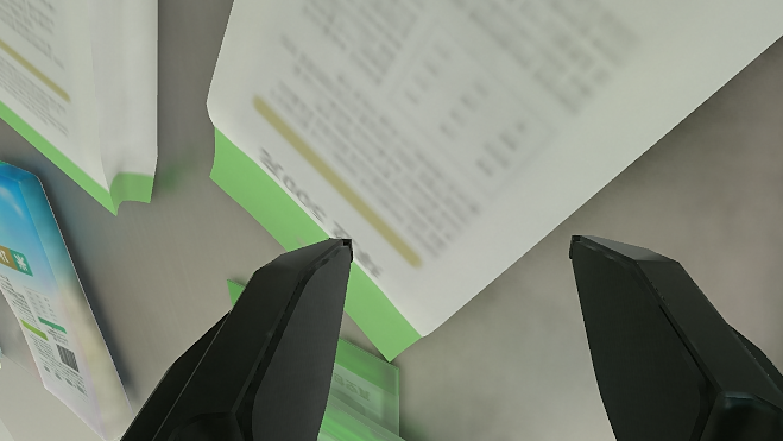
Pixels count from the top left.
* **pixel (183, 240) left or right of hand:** left
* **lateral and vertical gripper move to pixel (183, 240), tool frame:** 186 mm to the left, then 111 mm down
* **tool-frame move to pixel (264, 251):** 115 mm to the left, then 95 mm down, then 143 mm forward
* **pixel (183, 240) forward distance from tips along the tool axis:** 180 mm
